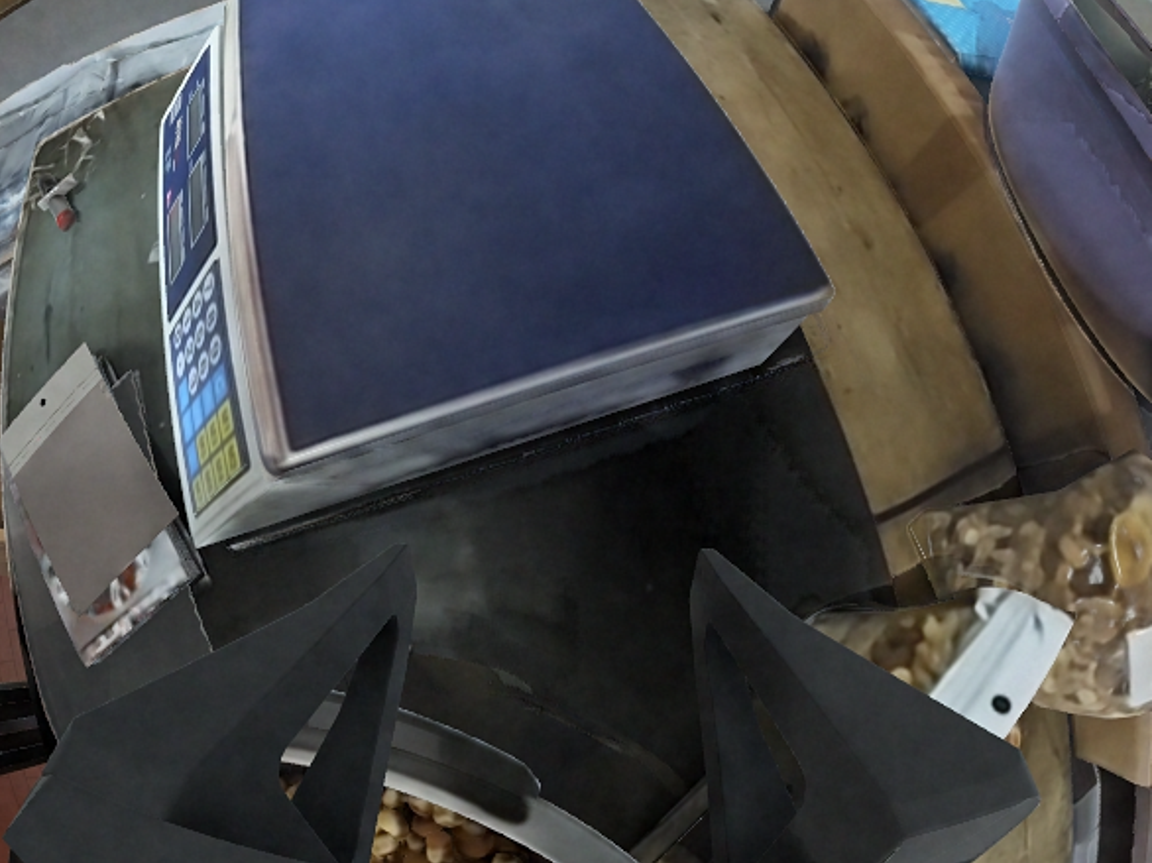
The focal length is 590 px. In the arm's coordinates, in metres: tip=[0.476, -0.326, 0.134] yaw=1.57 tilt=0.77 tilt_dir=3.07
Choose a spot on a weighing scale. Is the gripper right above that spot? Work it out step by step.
Weighing scale: pixel (592, 209)
Spot straight below the gripper: (533, 578)
Error right in the picture ≈ 0.017 m
Error up in the picture ≈ 0.136 m
Picture right, in the arm's axes = (cos(yaw), sin(yaw)) = (cos(1.57), sin(1.57)) = (0.001, 1.000)
Picture up, in the arm's axes = (-sin(yaw), cos(yaw)) = (-1.000, 0.001)
Move = error right × picture right + error up × picture up = 0.017 × (0.001, 1.000) + 0.136 × (-1.000, 0.001) = (-0.136, 0.017) m
Goal = tip + move = (0.476, -0.326) + (-0.136, 0.017) = (0.340, -0.309) m
Length of the move = √((-0.136)² + 0.017²) = 0.137 m
Lined up (within 0.02 m)? 0.137 ≥ 0.02, so no
